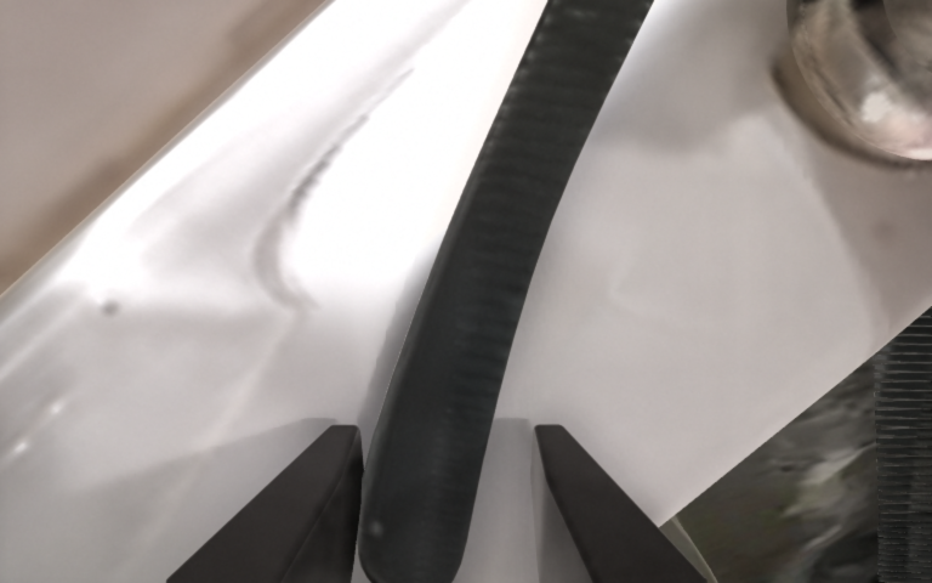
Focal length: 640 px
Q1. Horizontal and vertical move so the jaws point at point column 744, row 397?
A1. right by 4.5 cm; up by 0.6 cm

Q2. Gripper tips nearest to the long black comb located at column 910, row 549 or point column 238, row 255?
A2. point column 238, row 255

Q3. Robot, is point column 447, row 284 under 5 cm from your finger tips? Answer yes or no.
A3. yes

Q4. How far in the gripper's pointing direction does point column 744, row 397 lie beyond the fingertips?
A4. 0.6 cm

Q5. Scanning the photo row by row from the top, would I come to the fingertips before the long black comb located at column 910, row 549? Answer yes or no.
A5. yes

